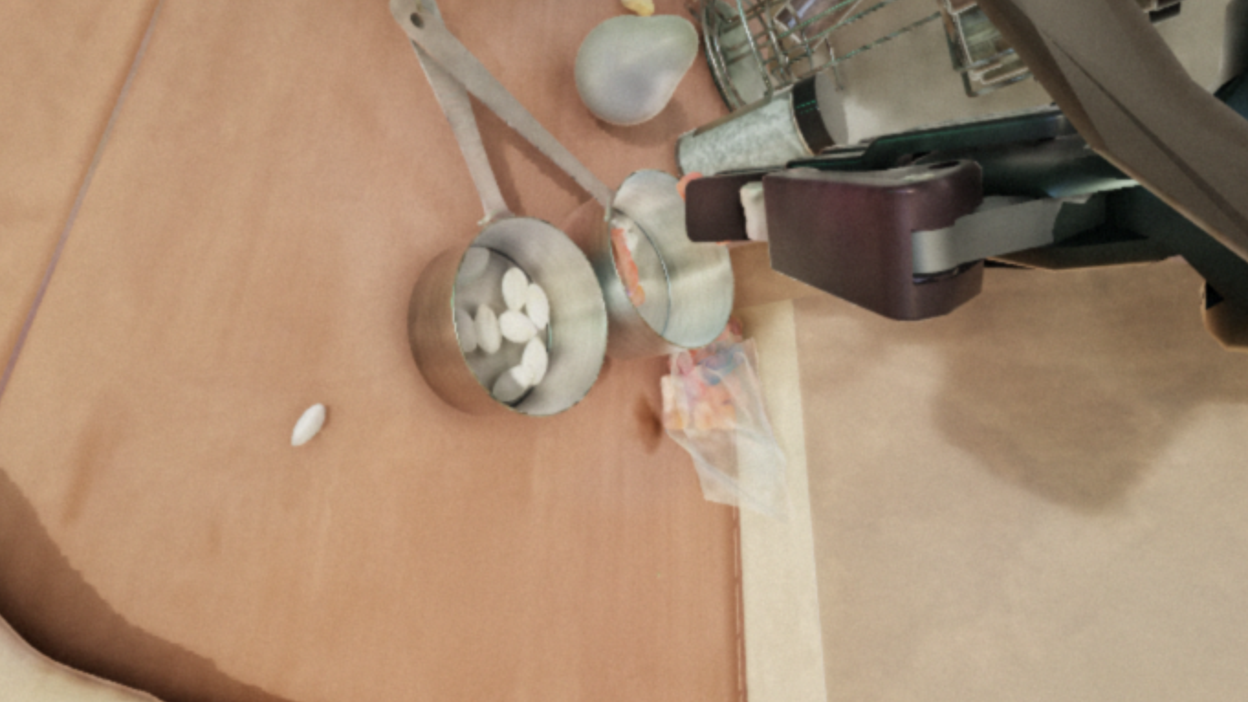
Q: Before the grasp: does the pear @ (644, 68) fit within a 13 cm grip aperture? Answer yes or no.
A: Yes
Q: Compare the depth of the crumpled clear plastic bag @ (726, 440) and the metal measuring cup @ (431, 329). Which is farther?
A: crumpled clear plastic bag
